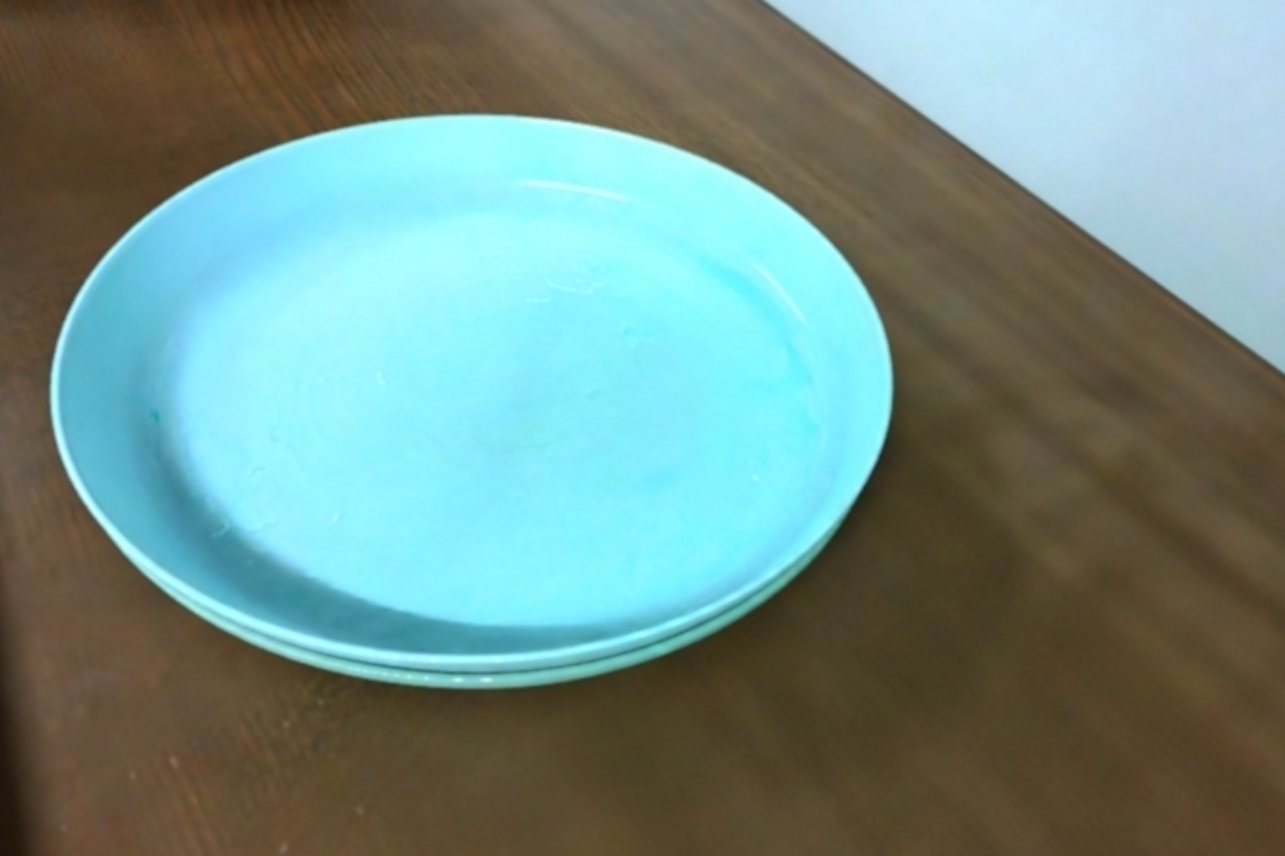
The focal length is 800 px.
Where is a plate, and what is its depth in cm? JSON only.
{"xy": [380, 293], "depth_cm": 21.6}
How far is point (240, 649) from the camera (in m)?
0.163
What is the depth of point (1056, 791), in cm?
17.4
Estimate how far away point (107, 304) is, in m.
0.179
